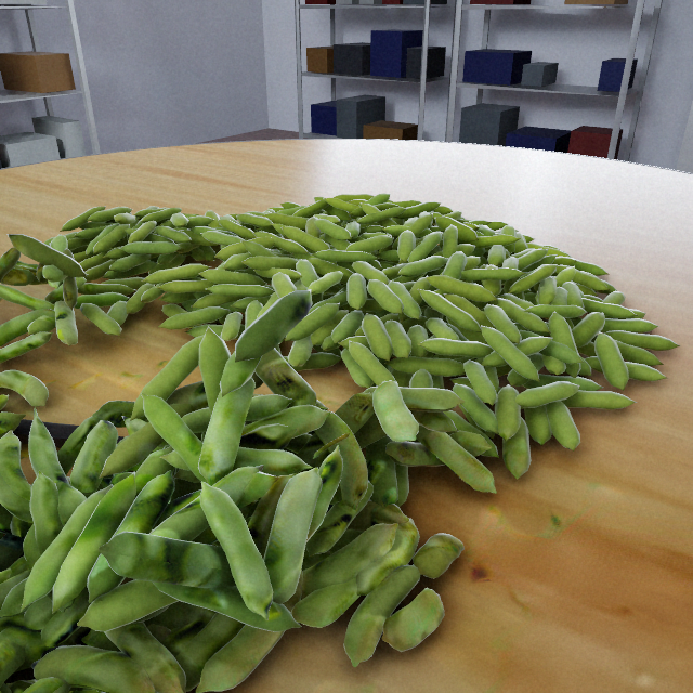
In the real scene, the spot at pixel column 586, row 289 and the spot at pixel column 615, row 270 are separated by 7.5 cm, point to point.
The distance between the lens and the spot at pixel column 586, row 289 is 47.8 cm.
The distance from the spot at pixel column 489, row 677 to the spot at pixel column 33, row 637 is 15.2 cm.
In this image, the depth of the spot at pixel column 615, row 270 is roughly 53.4 cm.
